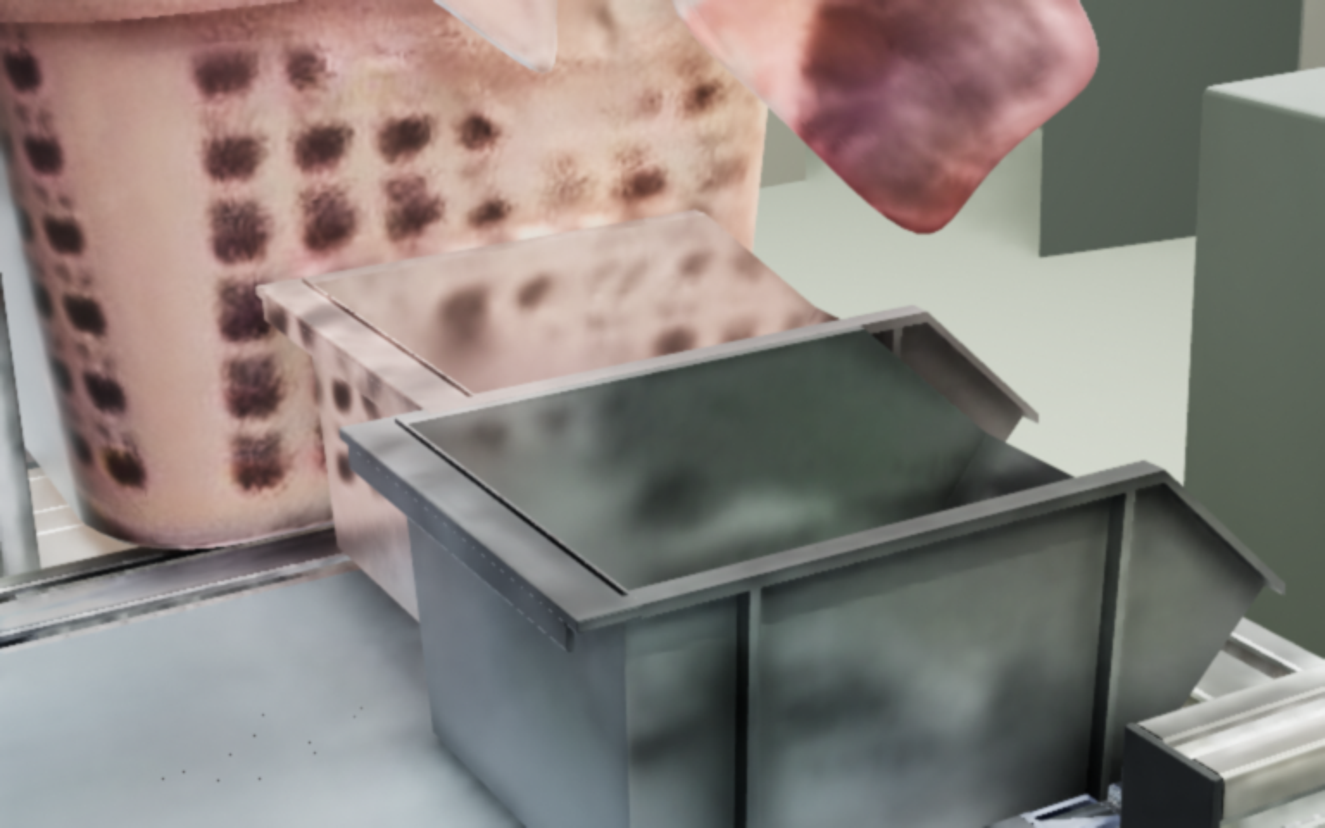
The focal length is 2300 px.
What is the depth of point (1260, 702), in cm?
51.5
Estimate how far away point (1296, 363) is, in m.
1.323
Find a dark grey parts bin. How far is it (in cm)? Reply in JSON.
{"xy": [590, 620], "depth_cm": 44.1}
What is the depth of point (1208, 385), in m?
1.394
